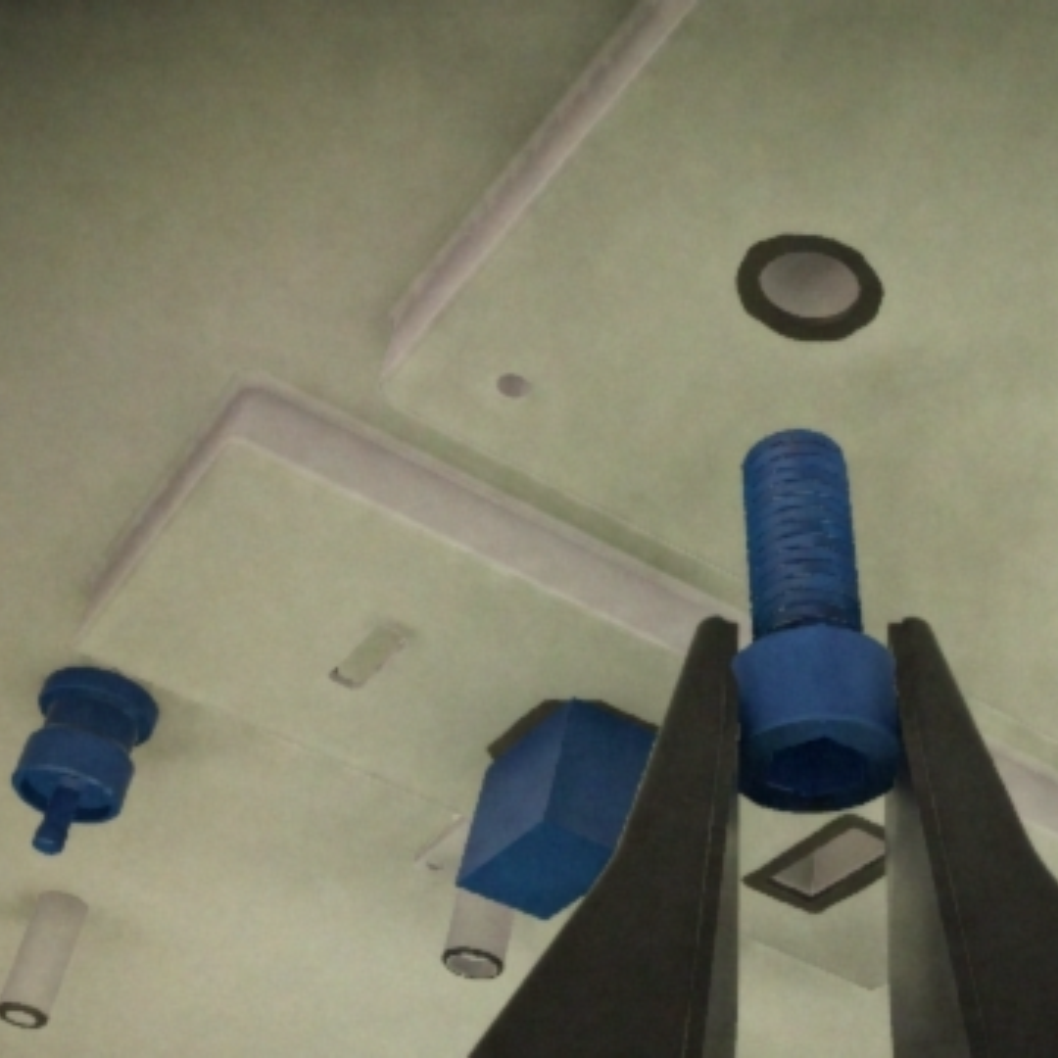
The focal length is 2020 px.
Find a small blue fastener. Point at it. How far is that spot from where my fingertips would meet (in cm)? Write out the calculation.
Where the fingertips would meet: pixel (820, 681), depth ≈ 15.4 cm
Small blue fastener: pixel (836, 736), depth ≈ 13.9 cm
Ahead = object depth − fingertip depth = 13.9 − 15.4 = -1.5 cm
Right of the fingertips ≈ 0.1 cm
Down from the fingertips ≈ 0.3 cm
Distance = √(ahead² + right² + down²) = √((-1.5)² + 0.1² + 0.3²) = 1.5 cm
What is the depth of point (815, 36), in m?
0.154
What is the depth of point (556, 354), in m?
0.185
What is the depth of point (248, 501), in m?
0.208
